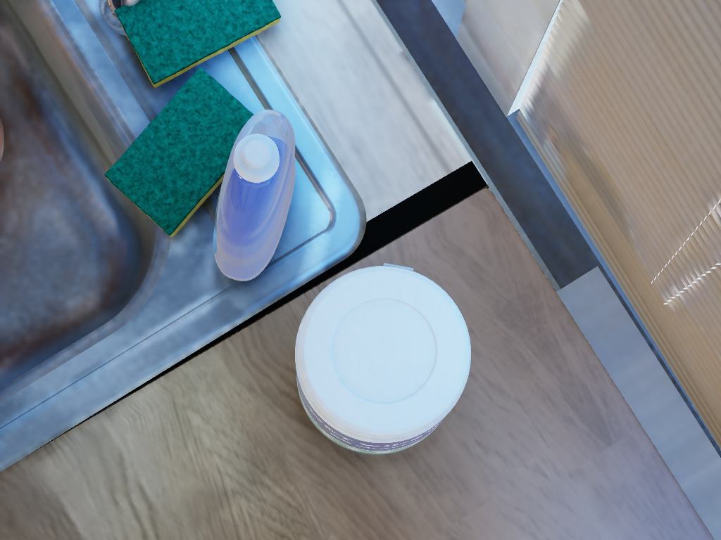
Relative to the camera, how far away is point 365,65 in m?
1.920

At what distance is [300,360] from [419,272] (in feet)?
0.758

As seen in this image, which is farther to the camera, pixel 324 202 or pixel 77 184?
pixel 77 184

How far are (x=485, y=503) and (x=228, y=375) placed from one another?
0.188 m

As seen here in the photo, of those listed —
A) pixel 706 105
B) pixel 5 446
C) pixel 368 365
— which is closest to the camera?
pixel 706 105

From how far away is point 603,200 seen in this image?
1838 millimetres

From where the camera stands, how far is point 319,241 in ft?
6.227

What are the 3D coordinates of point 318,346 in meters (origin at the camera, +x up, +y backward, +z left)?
(-0.045, -1.688, 0.025)

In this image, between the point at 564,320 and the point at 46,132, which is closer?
the point at 564,320

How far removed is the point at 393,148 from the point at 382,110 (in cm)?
2.6

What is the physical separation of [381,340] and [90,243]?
45.5cm

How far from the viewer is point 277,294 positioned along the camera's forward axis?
74.55 inches

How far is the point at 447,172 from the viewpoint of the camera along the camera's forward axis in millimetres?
1913

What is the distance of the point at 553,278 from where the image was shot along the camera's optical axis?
2155 mm

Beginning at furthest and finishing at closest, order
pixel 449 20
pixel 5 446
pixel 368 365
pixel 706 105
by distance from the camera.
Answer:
pixel 449 20 → pixel 5 446 → pixel 368 365 → pixel 706 105

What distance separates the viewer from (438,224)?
1905 mm

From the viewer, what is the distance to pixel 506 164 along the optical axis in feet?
6.945

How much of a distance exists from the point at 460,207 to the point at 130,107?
228 mm

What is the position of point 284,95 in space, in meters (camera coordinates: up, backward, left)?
(0.116, -1.908, 0.050)

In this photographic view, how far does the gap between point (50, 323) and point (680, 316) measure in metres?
0.503

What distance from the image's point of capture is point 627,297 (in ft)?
6.483

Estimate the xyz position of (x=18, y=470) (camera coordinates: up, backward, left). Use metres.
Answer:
(-0.131, -1.883, 0.223)

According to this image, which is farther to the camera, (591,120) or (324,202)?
(324,202)
